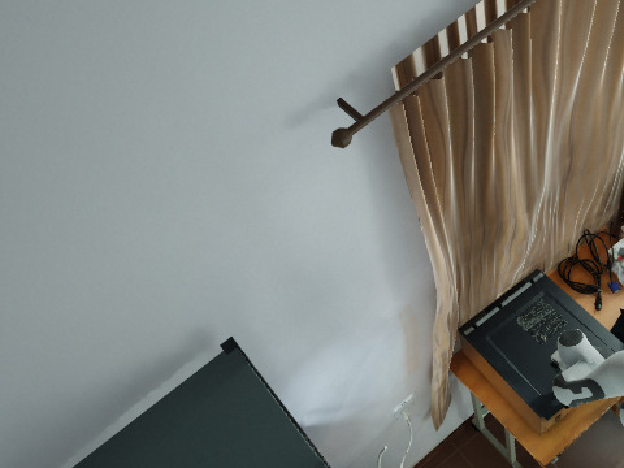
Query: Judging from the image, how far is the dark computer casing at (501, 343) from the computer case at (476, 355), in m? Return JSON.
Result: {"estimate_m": 0.10}
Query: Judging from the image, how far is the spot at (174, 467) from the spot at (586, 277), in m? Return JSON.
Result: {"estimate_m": 1.76}
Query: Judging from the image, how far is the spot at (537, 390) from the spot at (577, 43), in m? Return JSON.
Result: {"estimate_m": 1.13}
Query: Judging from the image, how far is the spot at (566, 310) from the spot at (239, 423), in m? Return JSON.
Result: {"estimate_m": 1.34}
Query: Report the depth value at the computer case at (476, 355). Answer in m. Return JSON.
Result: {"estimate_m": 2.48}
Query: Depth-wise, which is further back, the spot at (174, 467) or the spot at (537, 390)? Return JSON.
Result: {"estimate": "spot at (537, 390)"}
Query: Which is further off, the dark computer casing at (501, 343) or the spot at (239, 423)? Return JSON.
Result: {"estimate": "dark computer casing at (501, 343)"}
